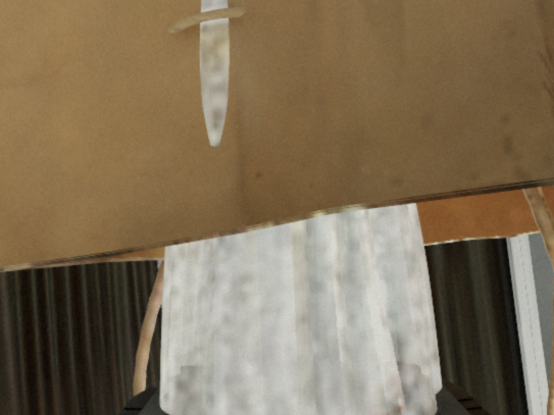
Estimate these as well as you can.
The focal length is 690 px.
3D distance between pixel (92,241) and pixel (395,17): 2.6 in
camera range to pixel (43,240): 5.2 in
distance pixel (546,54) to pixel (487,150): 0.5 in
